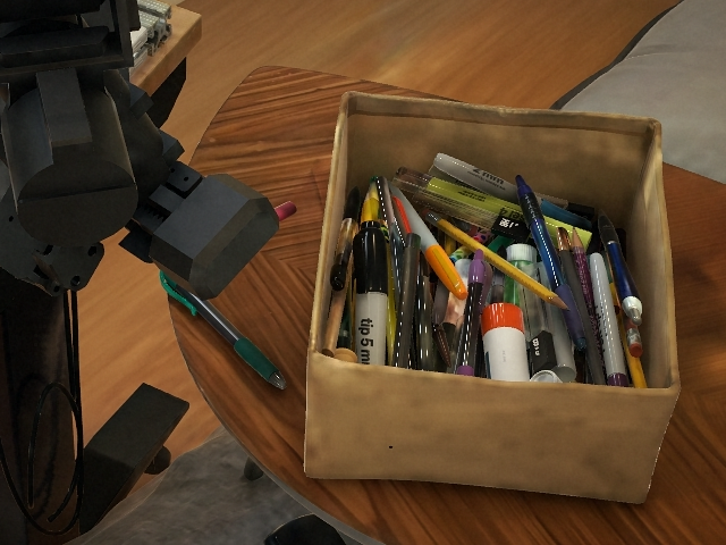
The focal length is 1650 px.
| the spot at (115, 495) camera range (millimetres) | 1930 |
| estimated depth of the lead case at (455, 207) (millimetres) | 1063 |
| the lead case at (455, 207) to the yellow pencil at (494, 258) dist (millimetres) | 52 |
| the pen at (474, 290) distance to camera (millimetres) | 1009 |
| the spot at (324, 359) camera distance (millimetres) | 887 |
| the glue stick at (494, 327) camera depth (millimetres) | 988 |
